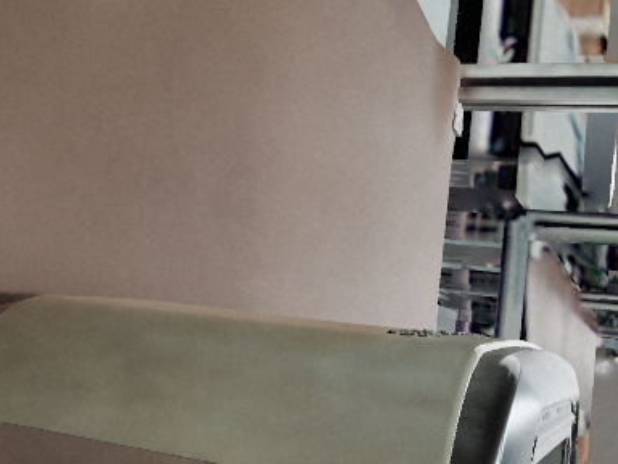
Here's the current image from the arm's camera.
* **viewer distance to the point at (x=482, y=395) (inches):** 7.7
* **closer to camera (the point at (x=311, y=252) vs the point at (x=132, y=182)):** point at (x=132, y=182)
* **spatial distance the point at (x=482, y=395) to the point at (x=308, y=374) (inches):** 1.7
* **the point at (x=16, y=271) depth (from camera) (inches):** 11.6
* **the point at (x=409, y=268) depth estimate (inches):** 30.8
